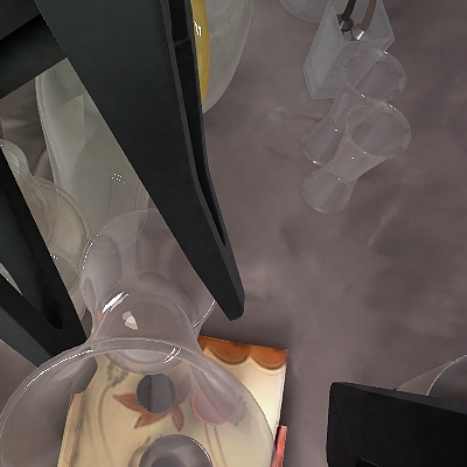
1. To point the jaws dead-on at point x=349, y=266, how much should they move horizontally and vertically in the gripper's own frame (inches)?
Go 6.4 in to the right and 3.2 in down.
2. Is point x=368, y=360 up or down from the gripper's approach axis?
In the gripper's own frame, pointing straight at point x=368, y=360 requires the gripper to move down.
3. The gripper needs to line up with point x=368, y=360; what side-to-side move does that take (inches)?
Estimate: 6.6 in to the right.
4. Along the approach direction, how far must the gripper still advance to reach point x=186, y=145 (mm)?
18 mm.
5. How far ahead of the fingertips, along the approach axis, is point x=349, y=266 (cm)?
Approximately 39.9 cm.
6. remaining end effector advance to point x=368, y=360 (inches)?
Around 14.1 in to go.
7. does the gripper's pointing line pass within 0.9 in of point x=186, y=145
no
